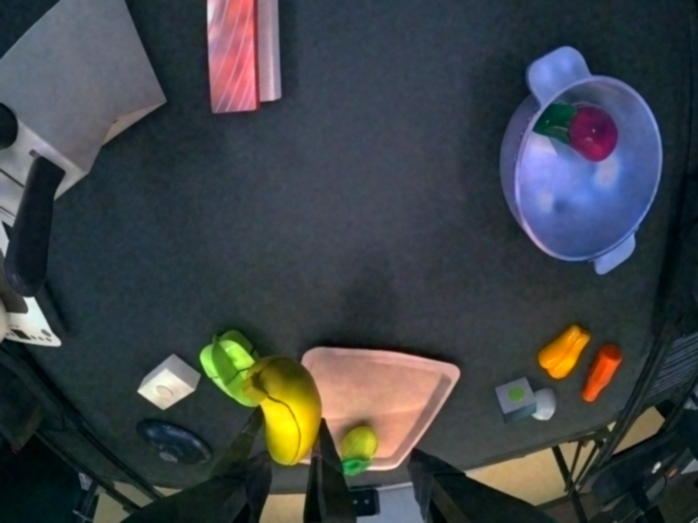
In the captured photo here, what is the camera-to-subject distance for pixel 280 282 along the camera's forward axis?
0.887ft

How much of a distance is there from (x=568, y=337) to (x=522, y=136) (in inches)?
9.09

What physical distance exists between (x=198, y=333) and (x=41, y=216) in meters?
0.220

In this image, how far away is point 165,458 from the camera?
0.380m

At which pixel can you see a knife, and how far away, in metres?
(34, 251), 0.091 metres

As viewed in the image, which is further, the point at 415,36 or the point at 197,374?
the point at 197,374

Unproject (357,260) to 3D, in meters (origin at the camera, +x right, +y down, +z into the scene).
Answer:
(0.006, -0.001, 0.260)

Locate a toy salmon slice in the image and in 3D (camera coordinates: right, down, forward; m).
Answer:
(227, 19), at (-0.063, -0.127, 0.147)

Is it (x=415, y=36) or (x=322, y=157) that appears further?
(x=322, y=157)

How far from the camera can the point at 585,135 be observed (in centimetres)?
17.0

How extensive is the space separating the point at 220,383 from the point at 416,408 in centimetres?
20.2

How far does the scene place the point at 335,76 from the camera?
0.641ft

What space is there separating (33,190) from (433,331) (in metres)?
0.294

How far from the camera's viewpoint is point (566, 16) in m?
0.166

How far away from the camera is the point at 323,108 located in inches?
8.09

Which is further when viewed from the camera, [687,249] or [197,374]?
[197,374]

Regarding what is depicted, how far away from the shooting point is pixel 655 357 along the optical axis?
0.319 m

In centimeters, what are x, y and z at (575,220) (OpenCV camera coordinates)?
(16.8, -3.1, 22.3)

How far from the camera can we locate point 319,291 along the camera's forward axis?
0.274 metres
